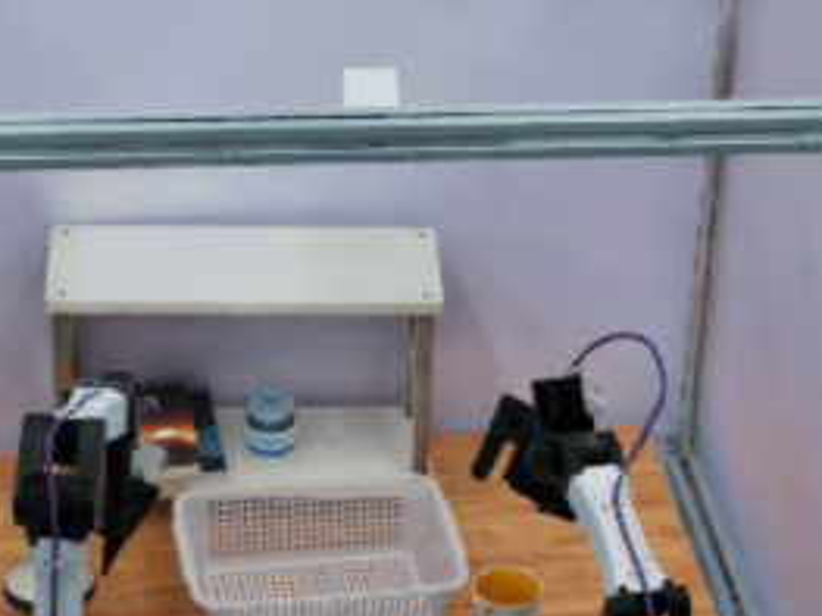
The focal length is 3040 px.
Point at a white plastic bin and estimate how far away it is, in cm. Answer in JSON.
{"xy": [423, 486], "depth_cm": 396.8}
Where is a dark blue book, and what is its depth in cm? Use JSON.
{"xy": [198, 411], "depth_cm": 413.2}
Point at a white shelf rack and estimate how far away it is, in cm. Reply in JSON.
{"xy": [232, 289], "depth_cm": 388.0}
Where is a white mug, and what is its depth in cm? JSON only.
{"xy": [514, 601], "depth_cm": 380.7}
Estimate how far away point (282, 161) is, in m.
2.790
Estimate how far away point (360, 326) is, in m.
4.170
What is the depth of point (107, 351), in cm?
412.3
